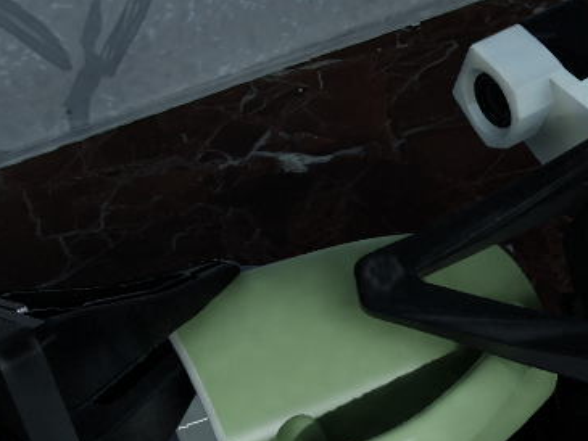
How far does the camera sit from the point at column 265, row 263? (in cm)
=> 62.8 cm
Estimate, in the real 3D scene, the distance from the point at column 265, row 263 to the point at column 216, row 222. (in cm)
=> 5.1 cm
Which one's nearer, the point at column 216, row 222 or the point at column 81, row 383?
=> the point at column 81, row 383
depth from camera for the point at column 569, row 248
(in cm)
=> 29.0 cm
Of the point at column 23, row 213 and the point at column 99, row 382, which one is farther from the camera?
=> the point at column 23, row 213
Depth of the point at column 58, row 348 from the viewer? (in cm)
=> 20.1 cm
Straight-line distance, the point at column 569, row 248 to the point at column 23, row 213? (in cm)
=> 46.9 cm
